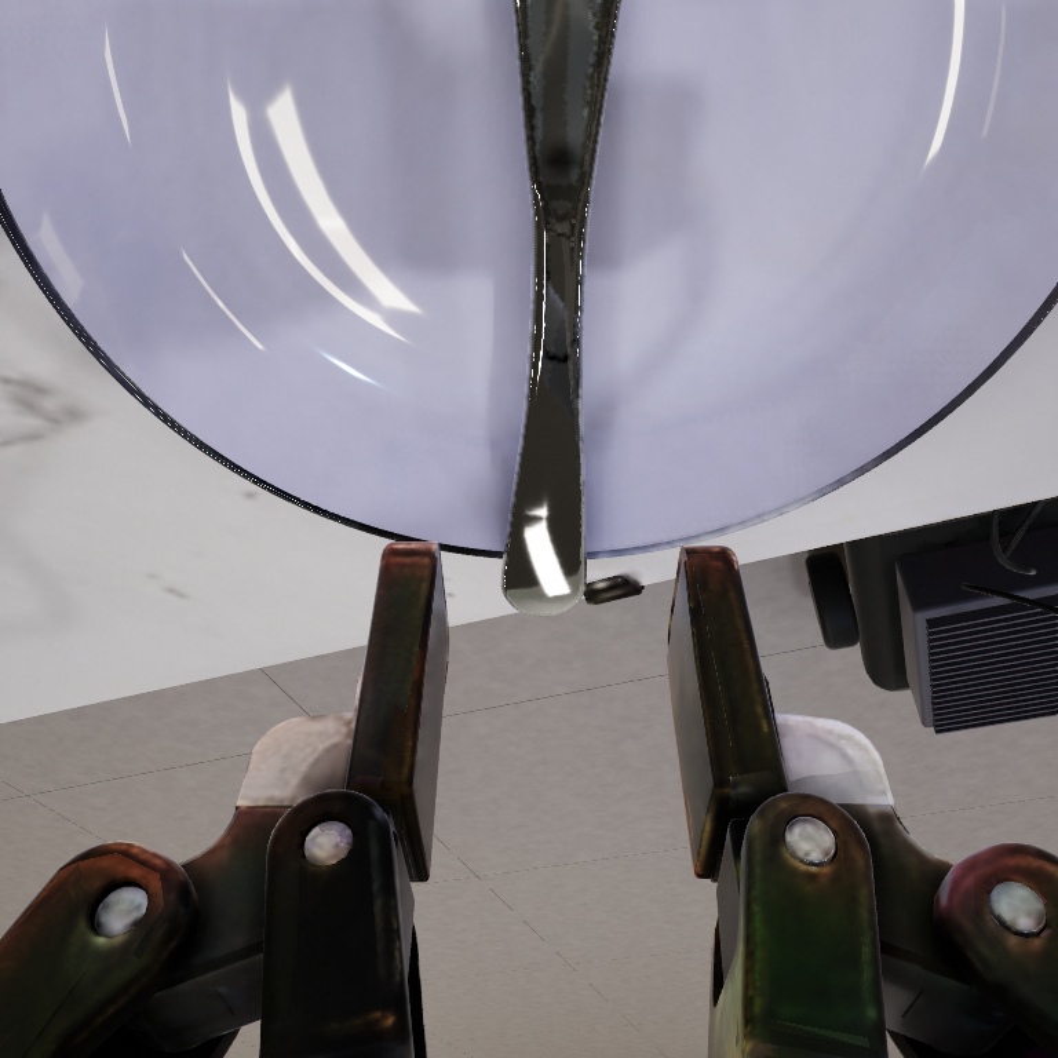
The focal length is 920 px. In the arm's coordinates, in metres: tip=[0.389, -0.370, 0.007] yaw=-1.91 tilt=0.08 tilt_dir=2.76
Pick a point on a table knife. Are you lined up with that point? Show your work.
Table knife: pixel (572, 98)
Where the gripper would land: (555, 360)
Error right in the image ≈ 0.002 m
Error up in the image ≈ 0.045 m
Image right, in the arm's axes = (cos(yaw), sin(yaw)) = (cos(-1.91), sin(-1.91)) = (-0.333, -0.943)
Image up, in the arm's axes = (-sin(yaw), cos(yaw)) = (0.943, -0.333)
Move = error right × image right + error up × image up = 0.002 × (-0.333, -0.943) + 0.045 × (0.943, -0.333) = (0.042, -0.017) m
New position = tip + move = (0.389, -0.370) + (0.042, -0.017) = (0.431, -0.387) m
Distance to move = √(0.042² + (-0.017)²) = 0.045 m
Lined up (within 0.02 m)? 0.045 ≥ 0.02, so no
